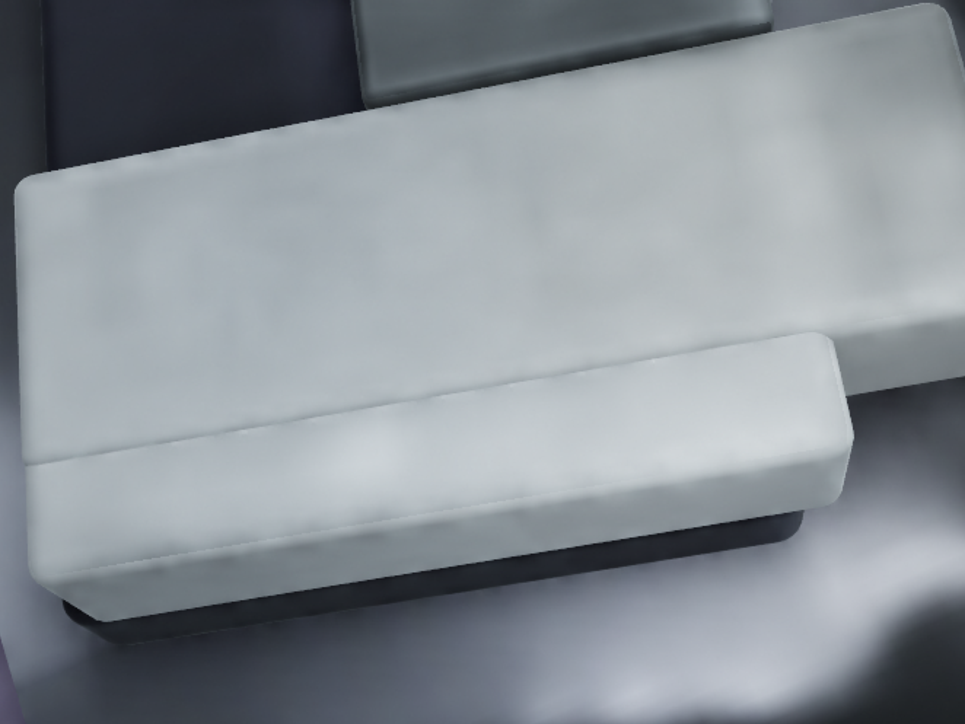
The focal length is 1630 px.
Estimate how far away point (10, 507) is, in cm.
24.5
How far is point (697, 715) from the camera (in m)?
0.22
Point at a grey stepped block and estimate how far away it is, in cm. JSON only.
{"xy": [678, 257], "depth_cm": 19.2}
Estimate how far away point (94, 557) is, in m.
0.19
